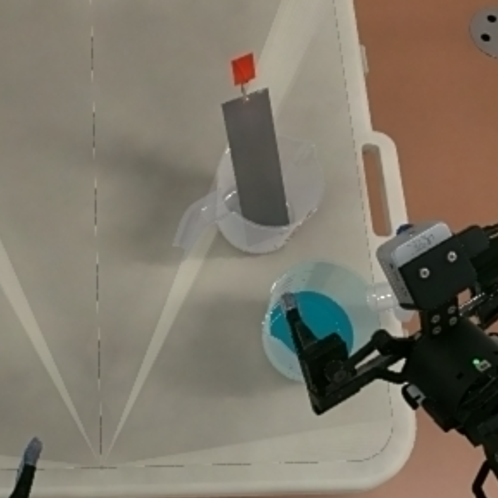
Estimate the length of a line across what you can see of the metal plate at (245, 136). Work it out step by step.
Real size ≈ 4.3 cm
Edges: (229, 145), (275, 137)
Size in the image = √((275 - 229)² + (145 - 137)²) = 47 px
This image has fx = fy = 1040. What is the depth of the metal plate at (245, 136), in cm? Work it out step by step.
Depth = focal length · real size / size in the image = 1040 · 4.3 / 47 = 95.1 cm
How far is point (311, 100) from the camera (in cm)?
102.4
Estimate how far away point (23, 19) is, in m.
1.05
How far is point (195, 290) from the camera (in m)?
0.94
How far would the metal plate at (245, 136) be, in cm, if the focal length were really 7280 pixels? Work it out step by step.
Depth = focal length · real size / size in the image = 7280 · 4.3 / 47 = 666.0 cm
